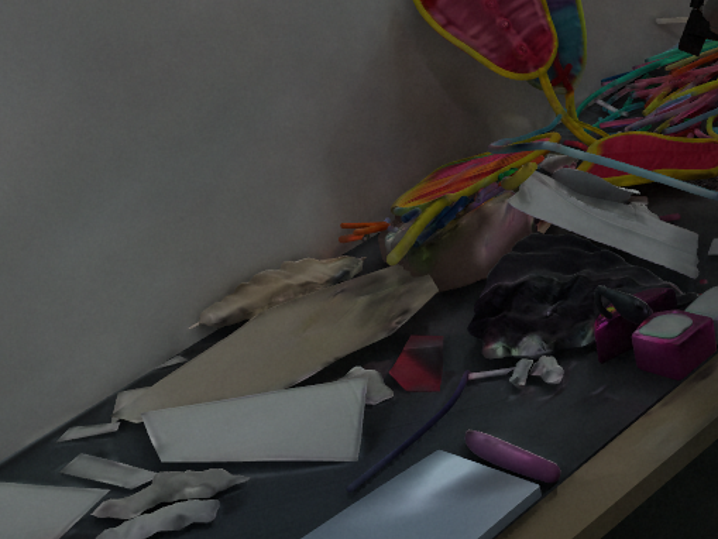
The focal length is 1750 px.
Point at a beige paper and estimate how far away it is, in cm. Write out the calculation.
Location: (319, 332)
Edges: (130, 421), (420, 276)
Size in pixels = sqrt((420 - 130)**2 + (421 - 276)**2) = 324 px
Real size ~ 29.2 cm
Distance from the camera = focal length * real size / size in pixels = 1750 * 29.2 / 324 = 157.7 cm
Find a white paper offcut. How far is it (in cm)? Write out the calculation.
Location: (171, 431)
Edges: (155, 448), (363, 418)
Size in pixels = sqrt((363 - 155)**2 + (448 - 418)**2) = 210 px
Real size ~ 17.2 cm
Distance from the camera = focal length * real size / size in pixels = 1750 * 17.2 / 210 = 143.3 cm
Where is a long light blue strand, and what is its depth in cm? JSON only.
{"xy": [560, 148], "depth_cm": 163.2}
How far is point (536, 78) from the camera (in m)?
1.945
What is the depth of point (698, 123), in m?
1.949
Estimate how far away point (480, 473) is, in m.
1.311
